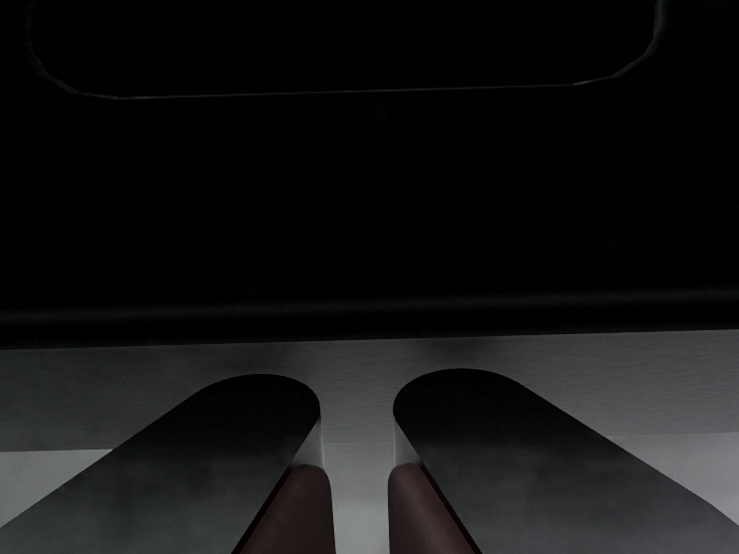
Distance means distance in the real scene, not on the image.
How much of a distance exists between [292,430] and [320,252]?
0.083 feet

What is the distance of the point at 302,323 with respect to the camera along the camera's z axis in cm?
9.9

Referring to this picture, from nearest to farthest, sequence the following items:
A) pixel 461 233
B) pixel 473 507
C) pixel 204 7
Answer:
pixel 473 507 → pixel 461 233 → pixel 204 7

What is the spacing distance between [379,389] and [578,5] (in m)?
0.133

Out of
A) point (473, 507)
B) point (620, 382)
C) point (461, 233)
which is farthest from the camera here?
point (620, 382)

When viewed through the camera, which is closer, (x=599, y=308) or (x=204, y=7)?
(x=599, y=308)

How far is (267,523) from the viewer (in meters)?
0.084

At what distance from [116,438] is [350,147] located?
0.104 m

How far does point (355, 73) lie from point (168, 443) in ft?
0.516

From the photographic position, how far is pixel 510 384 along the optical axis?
0.349 ft

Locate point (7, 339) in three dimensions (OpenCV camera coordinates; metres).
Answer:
(-0.050, 0.009, 0.100)

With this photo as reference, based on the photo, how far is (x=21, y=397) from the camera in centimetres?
12.8

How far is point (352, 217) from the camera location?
10.5 centimetres

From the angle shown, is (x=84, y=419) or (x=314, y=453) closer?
(x=314, y=453)

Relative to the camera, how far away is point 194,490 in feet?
0.288

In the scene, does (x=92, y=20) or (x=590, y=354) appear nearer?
(x=590, y=354)

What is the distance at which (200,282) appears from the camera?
0.334 feet

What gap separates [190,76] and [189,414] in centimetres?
15.2

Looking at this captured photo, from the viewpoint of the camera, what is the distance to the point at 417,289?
101mm

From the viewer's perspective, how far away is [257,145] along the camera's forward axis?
0.110 metres

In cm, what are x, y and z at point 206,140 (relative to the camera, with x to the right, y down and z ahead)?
(-2.5, -2.1, 11.0)

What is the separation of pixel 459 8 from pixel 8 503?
0.390m

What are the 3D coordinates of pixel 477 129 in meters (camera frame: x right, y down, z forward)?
(0.017, -0.023, 0.110)
